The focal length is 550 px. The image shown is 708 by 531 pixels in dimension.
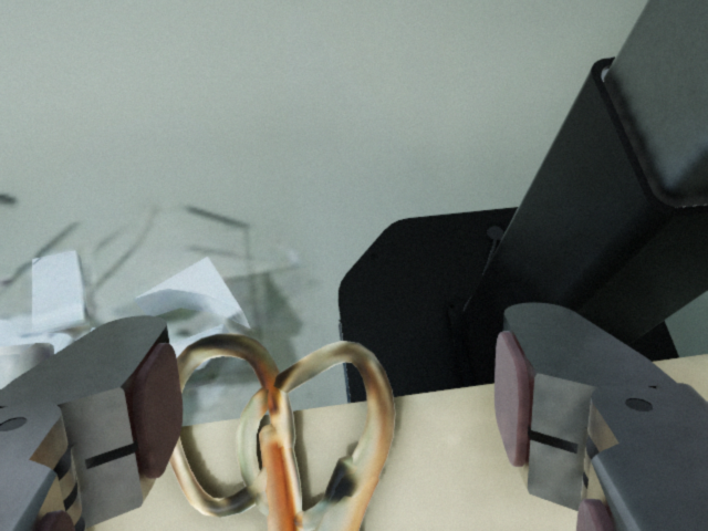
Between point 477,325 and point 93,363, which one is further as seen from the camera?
point 477,325

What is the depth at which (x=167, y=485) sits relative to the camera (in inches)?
7.40

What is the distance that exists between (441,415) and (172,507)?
0.10 meters

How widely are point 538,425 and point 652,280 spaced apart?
0.39m

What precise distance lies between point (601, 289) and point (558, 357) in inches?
14.22

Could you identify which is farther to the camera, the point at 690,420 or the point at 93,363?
the point at 93,363

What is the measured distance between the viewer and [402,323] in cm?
87.2

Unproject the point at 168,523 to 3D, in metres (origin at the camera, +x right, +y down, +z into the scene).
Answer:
(-0.062, 0.086, 0.183)

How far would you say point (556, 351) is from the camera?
0.13m

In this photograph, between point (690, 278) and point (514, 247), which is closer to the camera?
point (690, 278)

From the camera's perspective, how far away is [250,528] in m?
0.18

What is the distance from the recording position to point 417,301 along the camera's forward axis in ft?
2.92

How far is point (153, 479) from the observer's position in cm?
14.2

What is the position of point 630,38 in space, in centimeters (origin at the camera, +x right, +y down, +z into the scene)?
(18.9, -15.5, 37.3)

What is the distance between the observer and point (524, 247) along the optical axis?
572 millimetres

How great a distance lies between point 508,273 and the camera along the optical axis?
630 mm

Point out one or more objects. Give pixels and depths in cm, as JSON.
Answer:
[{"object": "dull orange scissors", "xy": [283, 488], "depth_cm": 18.0}]

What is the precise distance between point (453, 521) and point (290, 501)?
55 millimetres
